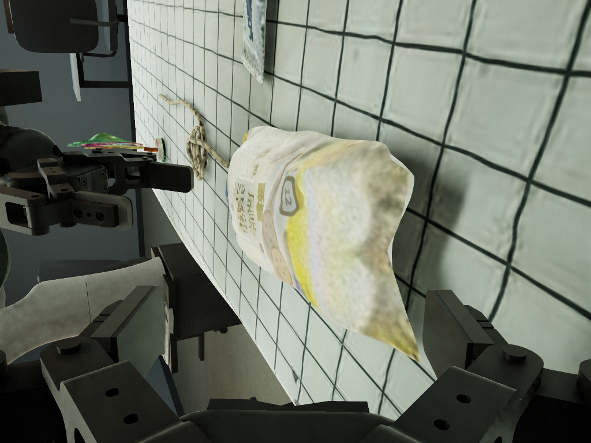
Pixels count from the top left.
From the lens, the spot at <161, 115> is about 77.7 cm away.
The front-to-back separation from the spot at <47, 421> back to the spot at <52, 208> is 18.9 cm.
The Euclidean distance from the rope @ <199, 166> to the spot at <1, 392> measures 45.6 cm.
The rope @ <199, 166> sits 53.8 cm from the camera.
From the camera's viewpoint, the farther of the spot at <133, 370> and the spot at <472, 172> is the spot at <472, 172>.
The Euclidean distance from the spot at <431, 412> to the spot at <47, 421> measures 8.2 cm.
